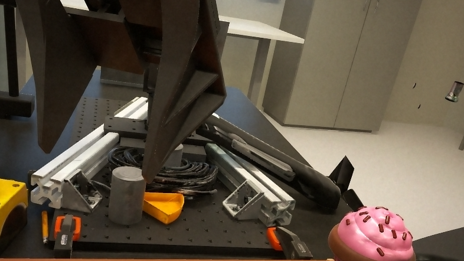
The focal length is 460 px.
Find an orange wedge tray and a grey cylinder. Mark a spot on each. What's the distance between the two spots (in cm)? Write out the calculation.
Orange wedge tray: at (164, 206), depth: about 62.7 cm
Grey cylinder: at (129, 185), depth: about 55.6 cm
Offset in the image plane: about 4.6 cm
Depth offset = 62.7 - 55.6 = 7.1 cm
Straight-line distance = sqrt(offset in the image plane^2 + depth offset^2) = sqrt(4.6^2 + 7.1^2) = 8.5 cm
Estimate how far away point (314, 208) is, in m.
0.75
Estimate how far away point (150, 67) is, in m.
0.71
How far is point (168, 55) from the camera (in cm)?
25.5
